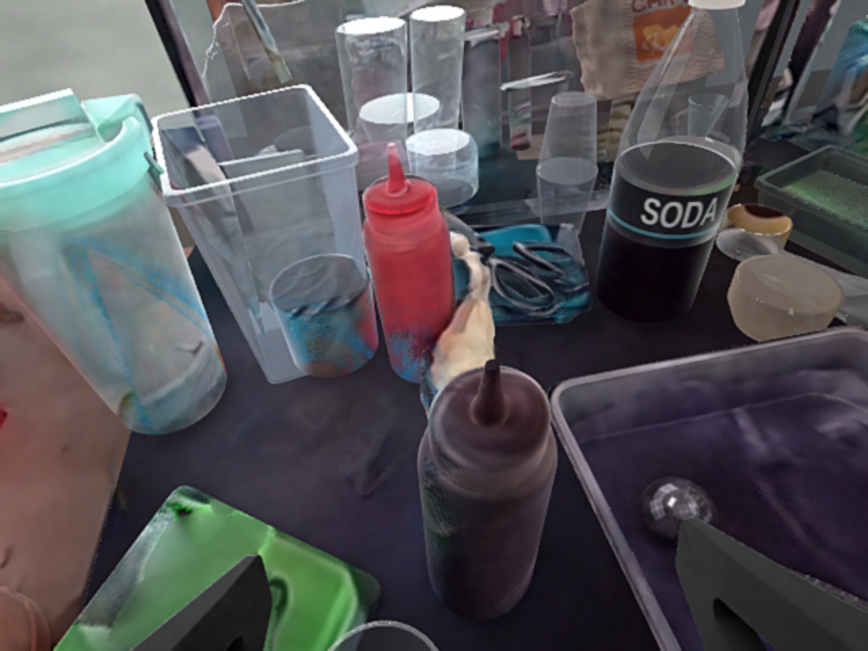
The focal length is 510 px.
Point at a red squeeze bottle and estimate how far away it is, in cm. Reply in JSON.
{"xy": [408, 285], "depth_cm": 36.5}
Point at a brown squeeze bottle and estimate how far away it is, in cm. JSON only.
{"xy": [507, 479], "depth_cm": 21.2}
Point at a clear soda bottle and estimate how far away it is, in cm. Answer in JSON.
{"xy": [682, 213], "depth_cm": 38.3}
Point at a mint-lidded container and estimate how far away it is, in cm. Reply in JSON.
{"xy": [91, 311], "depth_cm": 32.9}
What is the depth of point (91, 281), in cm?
31.7
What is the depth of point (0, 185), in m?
0.273
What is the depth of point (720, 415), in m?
0.386
